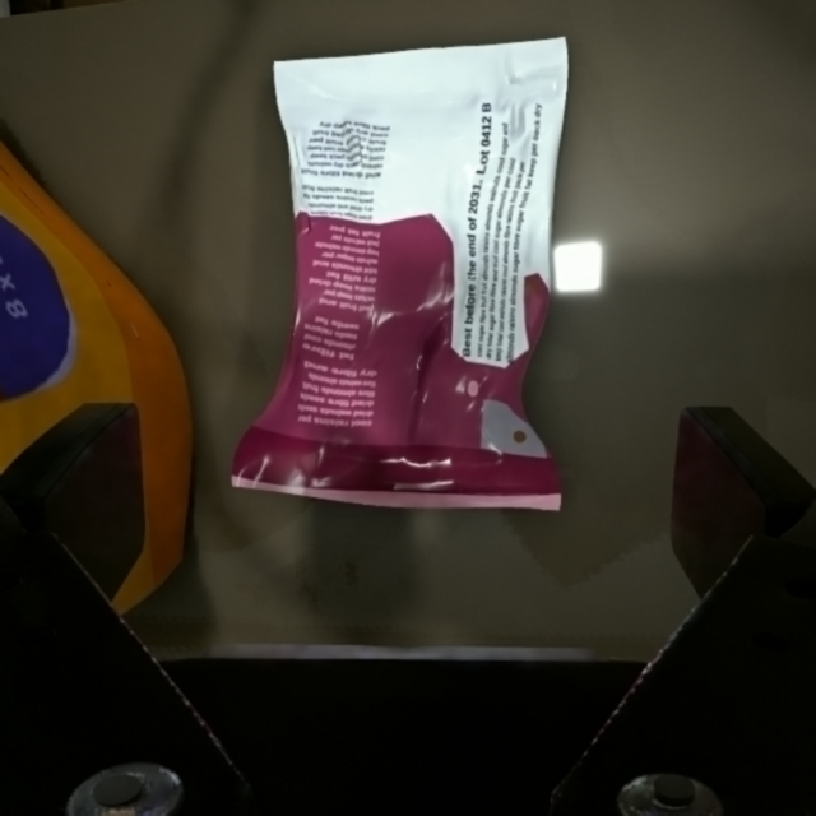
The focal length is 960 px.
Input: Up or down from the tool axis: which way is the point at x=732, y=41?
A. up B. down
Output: A. up
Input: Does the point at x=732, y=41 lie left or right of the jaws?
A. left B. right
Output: B. right
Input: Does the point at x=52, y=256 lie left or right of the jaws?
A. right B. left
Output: B. left
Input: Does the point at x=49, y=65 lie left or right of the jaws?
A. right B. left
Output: B. left
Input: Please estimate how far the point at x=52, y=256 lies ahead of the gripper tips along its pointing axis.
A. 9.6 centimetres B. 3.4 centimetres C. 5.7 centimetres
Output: A. 9.6 centimetres
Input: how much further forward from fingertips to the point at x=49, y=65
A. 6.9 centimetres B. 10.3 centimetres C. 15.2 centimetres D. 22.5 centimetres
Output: C. 15.2 centimetres
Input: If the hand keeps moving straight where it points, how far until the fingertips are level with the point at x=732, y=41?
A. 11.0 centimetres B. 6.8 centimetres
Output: A. 11.0 centimetres
